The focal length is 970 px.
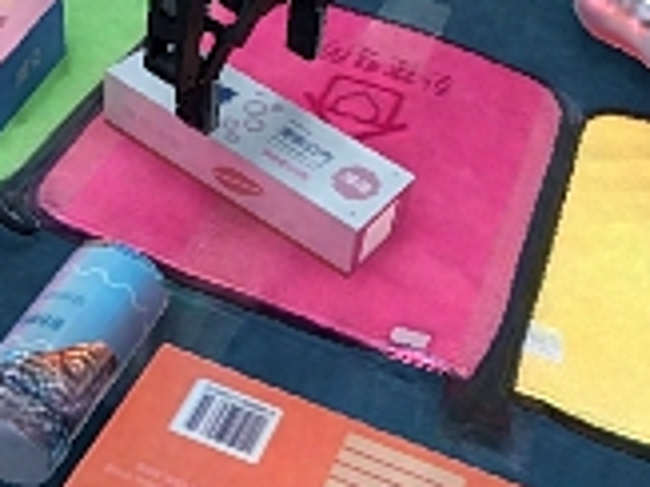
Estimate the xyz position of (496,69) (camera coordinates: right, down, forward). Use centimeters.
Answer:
(13.1, -13.3, 71.7)

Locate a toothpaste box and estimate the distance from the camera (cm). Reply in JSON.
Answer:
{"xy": [285, 165], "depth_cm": 55.5}

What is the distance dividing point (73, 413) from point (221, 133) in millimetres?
187

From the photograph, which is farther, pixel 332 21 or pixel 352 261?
pixel 332 21

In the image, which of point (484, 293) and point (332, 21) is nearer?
point (484, 293)

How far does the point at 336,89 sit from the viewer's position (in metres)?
0.676

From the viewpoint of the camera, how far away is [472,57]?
2.374 ft

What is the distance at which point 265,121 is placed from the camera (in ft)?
1.897

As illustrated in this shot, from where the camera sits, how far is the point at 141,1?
71.9 cm

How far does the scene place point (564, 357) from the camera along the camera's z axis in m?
0.542

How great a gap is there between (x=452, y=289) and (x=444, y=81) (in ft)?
0.649

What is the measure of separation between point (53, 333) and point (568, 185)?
347 millimetres

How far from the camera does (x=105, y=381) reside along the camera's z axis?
1.538 ft

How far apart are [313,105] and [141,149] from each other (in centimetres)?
12.1

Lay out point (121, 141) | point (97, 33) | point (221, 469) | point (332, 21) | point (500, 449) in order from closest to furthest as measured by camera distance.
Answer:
point (221, 469) → point (500, 449) → point (121, 141) → point (97, 33) → point (332, 21)

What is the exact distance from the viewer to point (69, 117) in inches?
24.56

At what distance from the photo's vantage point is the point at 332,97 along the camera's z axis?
2.197 ft

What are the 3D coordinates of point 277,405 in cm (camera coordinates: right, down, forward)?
(-2.0, 7.1, 44.6)
